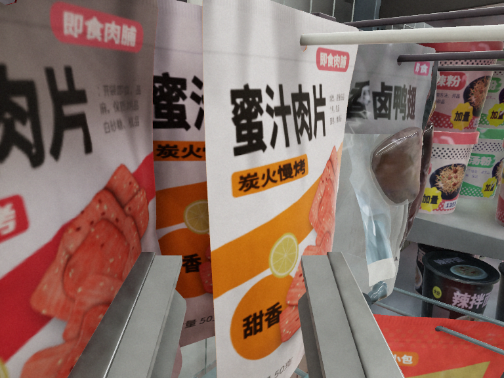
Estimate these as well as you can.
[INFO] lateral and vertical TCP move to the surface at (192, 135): 3 centimetres left / 1 centimetre up
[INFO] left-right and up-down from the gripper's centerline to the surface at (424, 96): 15 centimetres right / 1 centimetre up
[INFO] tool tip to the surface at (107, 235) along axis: 3 centimetres
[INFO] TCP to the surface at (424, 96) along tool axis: 24 centimetres
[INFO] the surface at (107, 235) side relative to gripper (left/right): left
